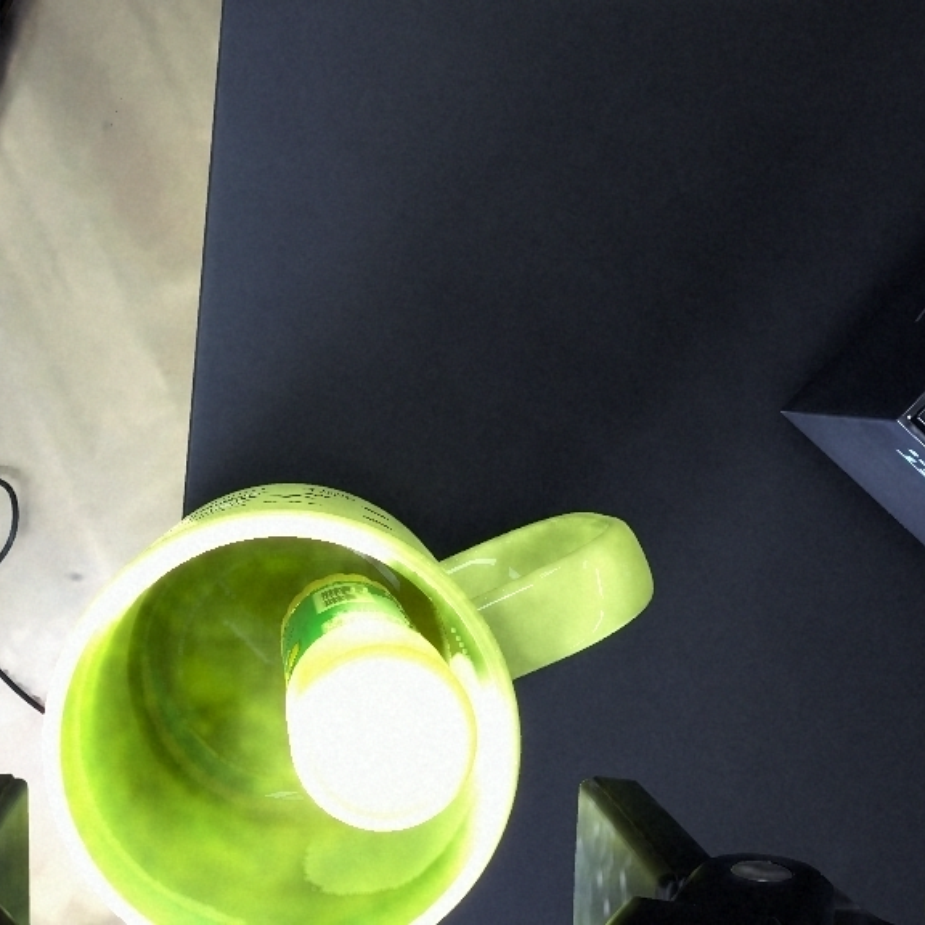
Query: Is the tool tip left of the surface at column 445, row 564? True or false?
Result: true
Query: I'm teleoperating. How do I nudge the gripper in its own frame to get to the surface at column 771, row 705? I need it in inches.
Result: right by 4.5 in, down by 0.9 in, forward by 7.3 in
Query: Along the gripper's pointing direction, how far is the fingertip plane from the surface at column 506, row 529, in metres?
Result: around 0.186 m
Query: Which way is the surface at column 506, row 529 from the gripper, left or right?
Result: right
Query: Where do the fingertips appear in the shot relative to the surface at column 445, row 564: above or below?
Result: below
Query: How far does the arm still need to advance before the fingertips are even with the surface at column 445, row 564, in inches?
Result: around 6.6 in
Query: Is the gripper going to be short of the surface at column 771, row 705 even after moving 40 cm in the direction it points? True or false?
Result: false
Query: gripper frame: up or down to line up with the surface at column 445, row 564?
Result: up
